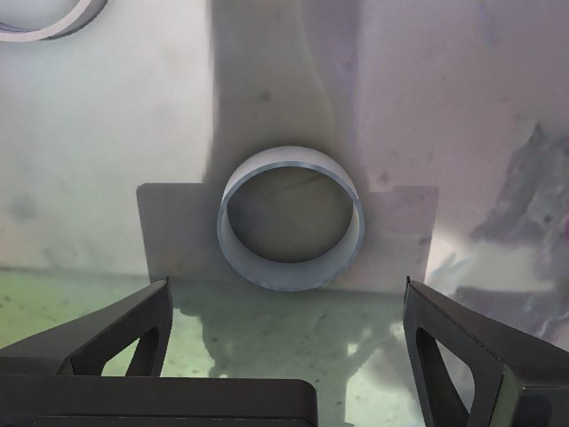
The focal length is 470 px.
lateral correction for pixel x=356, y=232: right
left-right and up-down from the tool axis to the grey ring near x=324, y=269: right 1.7 cm, then down 1.6 cm
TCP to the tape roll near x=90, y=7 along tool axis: 4.0 cm
